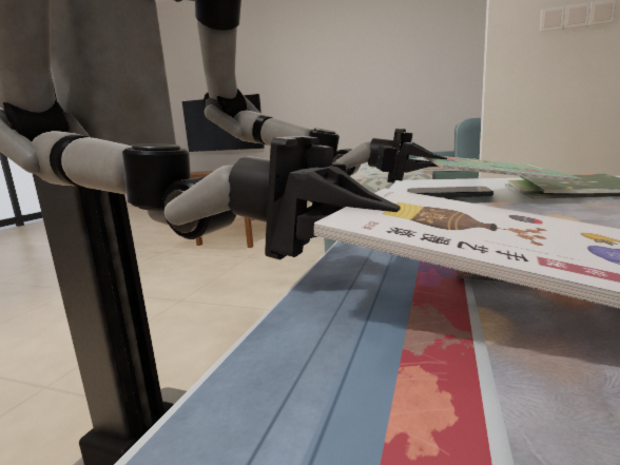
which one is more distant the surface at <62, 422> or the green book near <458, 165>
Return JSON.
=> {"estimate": "surface at <62, 422>"}
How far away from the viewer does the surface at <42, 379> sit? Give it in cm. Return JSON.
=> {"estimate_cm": 154.1}
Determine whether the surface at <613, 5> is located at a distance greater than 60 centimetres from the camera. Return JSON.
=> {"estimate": true}
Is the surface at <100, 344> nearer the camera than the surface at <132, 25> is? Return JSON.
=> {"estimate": false}
